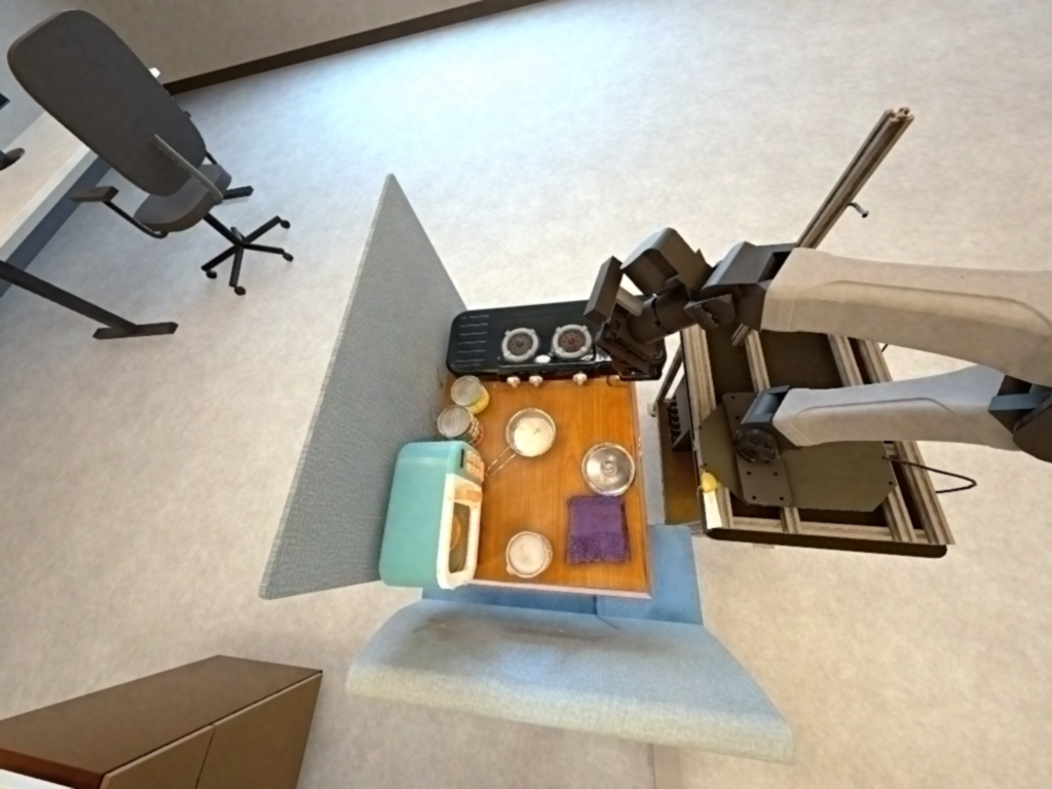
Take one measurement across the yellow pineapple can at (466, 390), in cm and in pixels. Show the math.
Actual span ≈ 8.6 cm
Edges: (456, 380), (484, 408)
Apparent span = √((484 - 456)² + (408 - 380)²) = 40 px
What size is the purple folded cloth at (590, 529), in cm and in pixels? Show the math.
Actual span ≈ 10.0 cm
Edges: (569, 529), (627, 529)
Apparent span = 627 - 569 = 58 px
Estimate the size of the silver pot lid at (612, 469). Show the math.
Actual span ≈ 9.9 cm
Edges: (581, 469), (635, 469)
Apparent span = 635 - 581 = 54 px
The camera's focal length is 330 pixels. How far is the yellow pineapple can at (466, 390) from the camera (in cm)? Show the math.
Depth = focal length · actual span / apparent span = 330 · 8.6 / 40 = 71.0 cm
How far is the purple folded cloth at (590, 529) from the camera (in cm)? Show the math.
Depth = focal length · actual span / apparent span = 330 · 10.0 / 58 = 56.9 cm
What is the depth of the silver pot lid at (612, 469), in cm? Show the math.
Depth = focal length · actual span / apparent span = 330 · 9.9 / 54 = 60.5 cm
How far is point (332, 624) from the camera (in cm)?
125.4
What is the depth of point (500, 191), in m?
2.090
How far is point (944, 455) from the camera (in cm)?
111.3
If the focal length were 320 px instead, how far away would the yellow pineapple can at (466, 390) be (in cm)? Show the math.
Depth = focal length · actual span / apparent span = 320 · 8.6 / 40 = 68.8 cm
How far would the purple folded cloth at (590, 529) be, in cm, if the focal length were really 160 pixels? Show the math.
Depth = focal length · actual span / apparent span = 160 · 10.0 / 58 = 27.6 cm
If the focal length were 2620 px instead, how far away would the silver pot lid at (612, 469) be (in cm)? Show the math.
Depth = focal length · actual span / apparent span = 2620 · 9.9 / 54 = 480.3 cm
